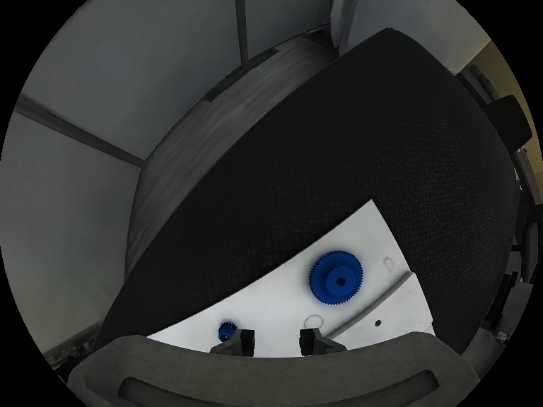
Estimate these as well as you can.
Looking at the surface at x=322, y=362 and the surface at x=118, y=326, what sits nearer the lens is the surface at x=322, y=362.
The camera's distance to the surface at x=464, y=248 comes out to 19.6 centimetres.
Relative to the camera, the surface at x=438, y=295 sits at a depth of 18.9 centimetres.
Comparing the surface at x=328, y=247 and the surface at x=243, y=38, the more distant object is the surface at x=243, y=38.
